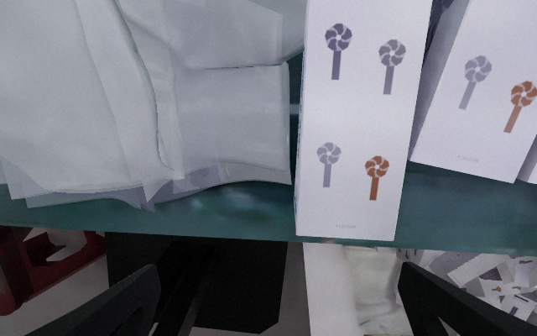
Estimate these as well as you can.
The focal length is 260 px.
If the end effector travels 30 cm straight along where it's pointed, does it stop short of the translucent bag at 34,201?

no

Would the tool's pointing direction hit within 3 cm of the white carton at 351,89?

no

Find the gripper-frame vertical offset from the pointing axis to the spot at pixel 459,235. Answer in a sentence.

Move 8.5 cm down.

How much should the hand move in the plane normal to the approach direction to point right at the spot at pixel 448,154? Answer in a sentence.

Move 11.4 cm right and 2.1 cm up.

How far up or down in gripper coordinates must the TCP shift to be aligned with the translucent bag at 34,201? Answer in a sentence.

It's 5.3 cm down.

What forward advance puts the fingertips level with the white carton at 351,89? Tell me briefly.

Roughly 9.1 cm.

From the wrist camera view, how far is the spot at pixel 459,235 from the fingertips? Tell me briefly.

Approximately 25.0 cm.

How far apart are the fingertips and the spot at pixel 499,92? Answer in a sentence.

It measures 17.4 cm.

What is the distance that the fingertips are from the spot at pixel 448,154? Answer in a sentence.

It's 14.3 cm.

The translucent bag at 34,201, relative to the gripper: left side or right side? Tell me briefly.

Left, as far as I can tell.

